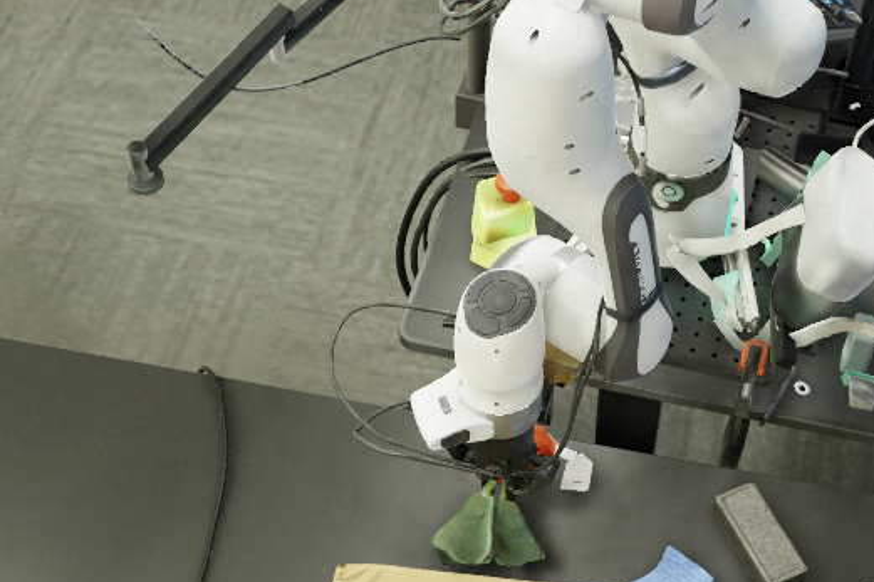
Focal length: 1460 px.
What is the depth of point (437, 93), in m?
3.053
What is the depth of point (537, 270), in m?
1.385
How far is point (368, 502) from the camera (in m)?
1.670
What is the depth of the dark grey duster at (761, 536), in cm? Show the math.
Physical size ≈ 5.5 cm
Endpoints: (737, 551), (780, 526)
Size in the image = sqrt((780 - 737)^2 + (551 - 526)^2) = 50 px
Depth = focal length * physical size / size in the image = 1460 * 5.5 / 50 = 160.6 cm
